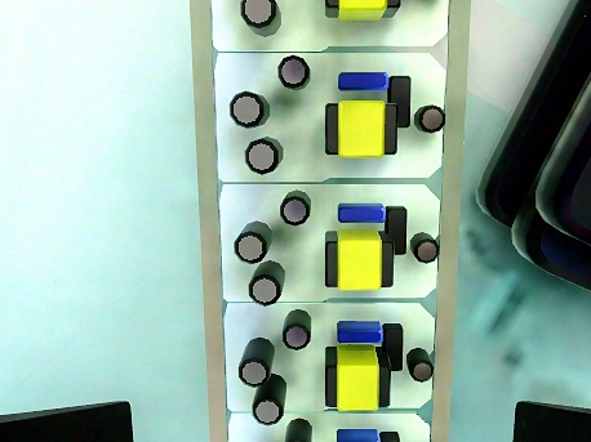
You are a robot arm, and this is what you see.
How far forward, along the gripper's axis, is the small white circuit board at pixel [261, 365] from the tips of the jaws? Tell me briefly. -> 2.8 centimetres forward.
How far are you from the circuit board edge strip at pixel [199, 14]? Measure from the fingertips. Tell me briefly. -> About 9.8 centimetres.
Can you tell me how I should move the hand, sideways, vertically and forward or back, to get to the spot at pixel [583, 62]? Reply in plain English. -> Looks like 5.6 centimetres to the right, 7.2 centimetres up and 3.0 centimetres forward.
